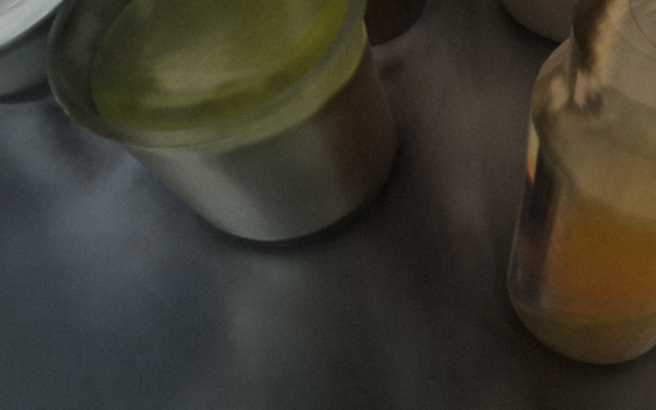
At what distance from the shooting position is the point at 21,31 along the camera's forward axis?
0.28 meters

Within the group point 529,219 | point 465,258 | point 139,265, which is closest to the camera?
point 529,219

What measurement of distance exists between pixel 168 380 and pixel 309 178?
0.311ft

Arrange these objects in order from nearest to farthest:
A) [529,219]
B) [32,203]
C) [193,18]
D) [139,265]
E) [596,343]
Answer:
[529,219]
[596,343]
[193,18]
[139,265]
[32,203]

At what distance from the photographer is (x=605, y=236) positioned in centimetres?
15.9

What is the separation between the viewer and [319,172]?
0.25m

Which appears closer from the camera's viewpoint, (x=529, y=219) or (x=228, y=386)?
(x=529, y=219)

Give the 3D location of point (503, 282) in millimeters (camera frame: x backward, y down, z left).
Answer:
(-273, 28, -64)

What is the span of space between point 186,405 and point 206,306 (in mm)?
38

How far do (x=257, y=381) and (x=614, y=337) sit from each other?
0.409ft

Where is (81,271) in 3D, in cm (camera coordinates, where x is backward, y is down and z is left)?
(-30.8, 2.7, 10.2)

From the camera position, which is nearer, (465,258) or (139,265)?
(465,258)

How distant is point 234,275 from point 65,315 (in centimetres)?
7.1

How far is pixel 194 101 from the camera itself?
237mm

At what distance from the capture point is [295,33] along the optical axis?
0.803 feet

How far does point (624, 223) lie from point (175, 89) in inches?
5.84

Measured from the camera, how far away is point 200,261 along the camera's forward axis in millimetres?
300

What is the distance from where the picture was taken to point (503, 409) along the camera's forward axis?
0.825 ft

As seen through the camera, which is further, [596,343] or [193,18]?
[193,18]

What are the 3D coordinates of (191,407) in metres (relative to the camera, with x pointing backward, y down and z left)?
(-0.271, 0.074, 0.050)

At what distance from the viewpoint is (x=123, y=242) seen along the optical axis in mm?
311

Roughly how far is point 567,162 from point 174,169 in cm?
12.7

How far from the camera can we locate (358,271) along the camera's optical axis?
0.937ft
